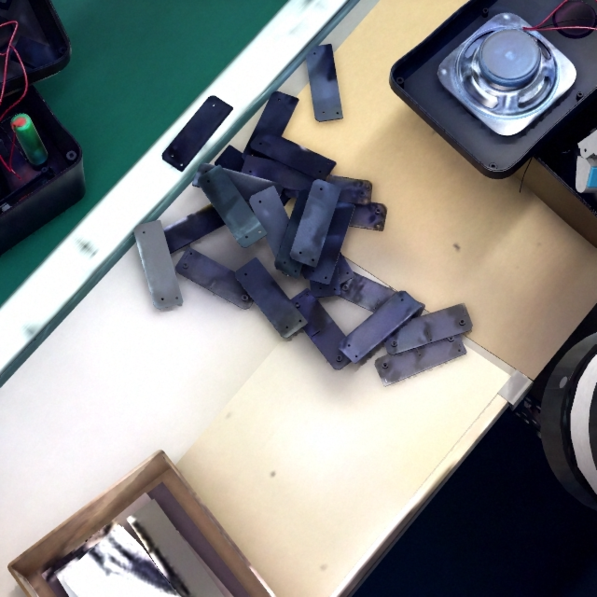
- What's the distance to the brown cardboard box at <125, 492> from the camera position?
- around 1.36 m
- What's the distance to the dark blue cover plate at <308, 165> from the camera position?
- around 1.46 m
- What's the distance to the surface at <258, 520> from the camera position?
- around 1.37 m
- What's the distance to the surface at <347, 409> from the camera position?
- around 1.40 m
- What's the distance to the surface at <557, 177> from the camera position?
- around 1.37 m
- What's the distance to the surface at <340, 275> from the camera position?
- around 1.43 m
- What's the depth of the surface at <78, 200> in this frame?
- around 1.49 m
- How far back from the lens is the surface at <127, 275>?
- around 1.46 m
